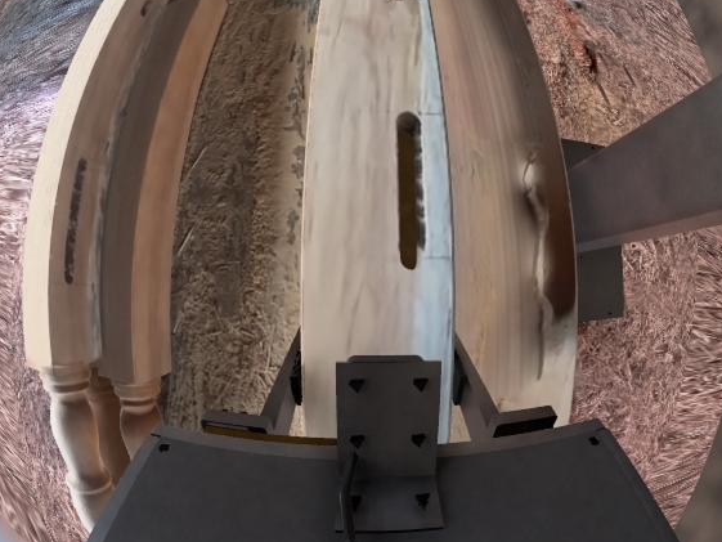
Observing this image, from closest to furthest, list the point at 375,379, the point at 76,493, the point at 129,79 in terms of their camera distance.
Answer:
the point at 375,379
the point at 76,493
the point at 129,79

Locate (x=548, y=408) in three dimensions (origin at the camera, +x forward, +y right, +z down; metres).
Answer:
(0.102, 0.072, 0.053)

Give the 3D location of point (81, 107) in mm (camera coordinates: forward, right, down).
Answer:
(215, -288, -168)

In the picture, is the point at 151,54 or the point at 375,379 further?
the point at 151,54

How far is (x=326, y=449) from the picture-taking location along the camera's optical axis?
8.9 cm

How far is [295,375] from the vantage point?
14.2 cm

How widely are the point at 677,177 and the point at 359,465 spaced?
468mm

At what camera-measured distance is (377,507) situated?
0.068 meters

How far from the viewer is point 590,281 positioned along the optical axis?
717 millimetres

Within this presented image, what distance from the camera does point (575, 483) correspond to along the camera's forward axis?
67 mm

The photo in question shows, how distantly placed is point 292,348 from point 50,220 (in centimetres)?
27.7

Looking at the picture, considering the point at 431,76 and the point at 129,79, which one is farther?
the point at 129,79

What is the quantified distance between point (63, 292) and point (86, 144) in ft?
0.502

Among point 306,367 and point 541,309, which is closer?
point 306,367

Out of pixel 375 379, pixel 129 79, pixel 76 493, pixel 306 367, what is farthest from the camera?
pixel 129 79

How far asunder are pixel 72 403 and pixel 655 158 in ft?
2.486

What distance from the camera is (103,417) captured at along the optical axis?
0.283 meters

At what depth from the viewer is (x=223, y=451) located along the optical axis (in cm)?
8.5

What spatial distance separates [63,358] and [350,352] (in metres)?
0.293

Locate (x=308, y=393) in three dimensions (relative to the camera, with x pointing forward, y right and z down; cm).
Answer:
(15.0, -2.6, 6.0)

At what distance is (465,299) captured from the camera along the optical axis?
0.857 feet

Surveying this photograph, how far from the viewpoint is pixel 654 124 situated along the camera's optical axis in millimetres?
277

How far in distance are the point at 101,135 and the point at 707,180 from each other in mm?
684
